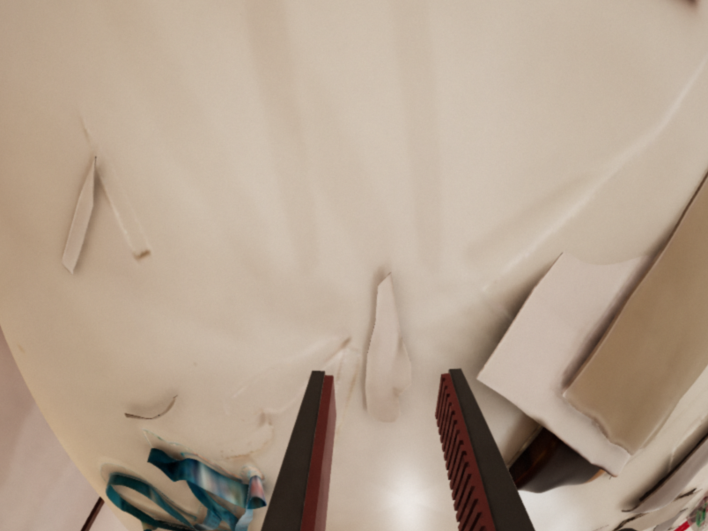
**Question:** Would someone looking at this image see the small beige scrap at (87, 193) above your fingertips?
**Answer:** Yes.

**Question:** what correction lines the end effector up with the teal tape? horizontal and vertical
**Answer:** 110 millimetres to the left, 99 millimetres down.

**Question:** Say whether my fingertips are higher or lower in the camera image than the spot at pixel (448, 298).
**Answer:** Lower.

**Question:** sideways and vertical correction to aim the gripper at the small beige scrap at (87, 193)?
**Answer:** 129 millimetres to the left, 73 millimetres up.

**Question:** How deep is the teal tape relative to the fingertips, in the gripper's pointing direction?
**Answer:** Approx. 13 millimetres.

